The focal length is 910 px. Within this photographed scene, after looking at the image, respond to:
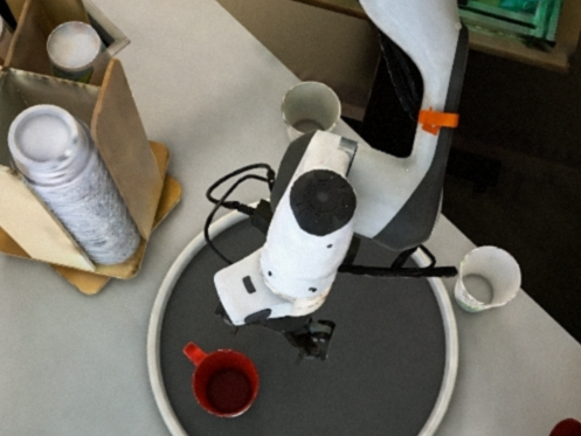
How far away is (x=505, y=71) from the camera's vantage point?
2.461 meters

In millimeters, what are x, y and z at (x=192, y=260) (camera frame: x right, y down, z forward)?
(-148, 64, 1375)

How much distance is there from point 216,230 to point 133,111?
31.4 cm

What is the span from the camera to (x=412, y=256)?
1382 mm

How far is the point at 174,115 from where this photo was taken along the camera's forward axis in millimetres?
1470

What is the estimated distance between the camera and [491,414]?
4.391ft

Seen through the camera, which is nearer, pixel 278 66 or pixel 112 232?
pixel 112 232

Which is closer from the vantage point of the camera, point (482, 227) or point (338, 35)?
point (482, 227)

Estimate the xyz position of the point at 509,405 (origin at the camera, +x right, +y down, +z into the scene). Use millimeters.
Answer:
(326, 279, 1343)

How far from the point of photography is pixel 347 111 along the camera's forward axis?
2.416 metres

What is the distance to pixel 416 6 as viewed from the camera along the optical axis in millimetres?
937

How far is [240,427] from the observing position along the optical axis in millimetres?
1303

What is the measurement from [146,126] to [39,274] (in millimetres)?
287

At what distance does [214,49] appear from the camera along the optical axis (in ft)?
4.942

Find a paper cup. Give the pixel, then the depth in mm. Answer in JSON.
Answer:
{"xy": [479, 274], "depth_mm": 1392}

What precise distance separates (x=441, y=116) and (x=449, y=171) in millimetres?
1346

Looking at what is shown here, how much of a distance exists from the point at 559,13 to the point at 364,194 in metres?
0.838
